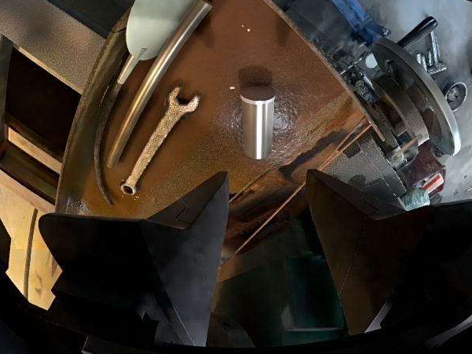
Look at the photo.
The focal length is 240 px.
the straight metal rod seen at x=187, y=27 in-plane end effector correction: left: 41 millimeters, then up: 74 millimeters
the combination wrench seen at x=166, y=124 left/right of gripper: left
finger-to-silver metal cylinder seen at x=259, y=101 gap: 49 millimeters
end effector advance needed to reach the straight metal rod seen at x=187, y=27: 35 millimeters
